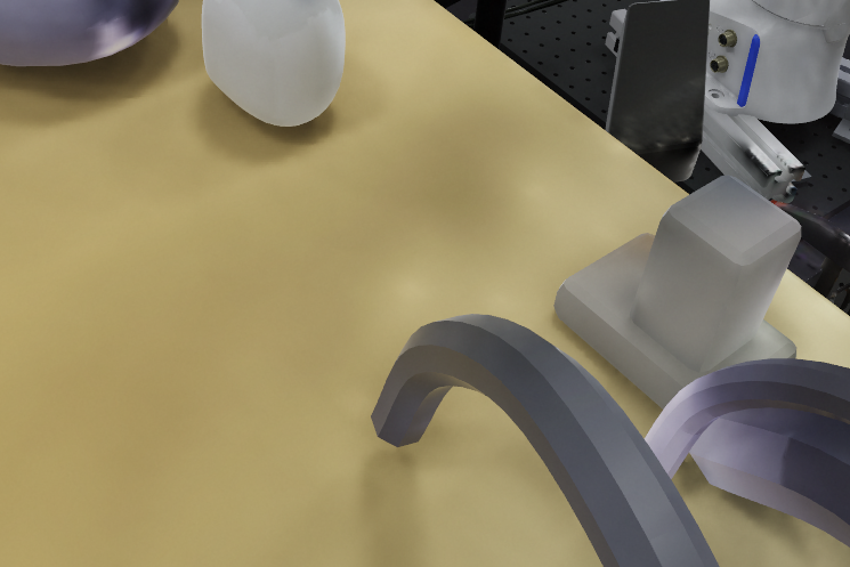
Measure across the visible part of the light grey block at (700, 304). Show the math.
Actual size ≈ 3.1 cm
Edge pixels: (612, 366), (800, 234)
Size in pixels = √((800 - 612)² + (366 - 234)²) = 230 px
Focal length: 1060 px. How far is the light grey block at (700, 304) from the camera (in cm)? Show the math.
Distance from the camera = focal length · actual size / size in pixels = 1060 · 3.1 / 230 = 14.3 cm
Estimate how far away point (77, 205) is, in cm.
15.3
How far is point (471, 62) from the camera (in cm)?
19.1
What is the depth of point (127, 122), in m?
0.17
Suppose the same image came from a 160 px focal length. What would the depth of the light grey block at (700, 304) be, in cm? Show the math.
Distance from the camera = focal length · actual size / size in pixels = 160 · 3.1 / 230 = 2.2 cm
